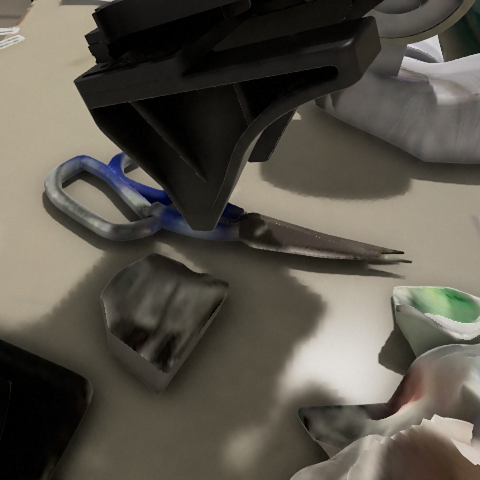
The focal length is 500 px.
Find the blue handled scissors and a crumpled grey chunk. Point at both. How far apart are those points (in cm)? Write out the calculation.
Blue handled scissors: at (283, 234), depth ≈ 25.0 cm
Crumpled grey chunk: at (151, 304), depth ≈ 21.3 cm
Difference in the image plane ≈ 7.0 cm
Depth difference = 25.0 - 21.3 = 3.7 cm
Distance = sqrt(difference in the image plane^2 + depth difference^2) = sqrt(7.0^2 + 3.7^2) = 7.9 cm
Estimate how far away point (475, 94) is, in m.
0.27
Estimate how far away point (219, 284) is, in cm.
21.9
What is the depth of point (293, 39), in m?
0.14
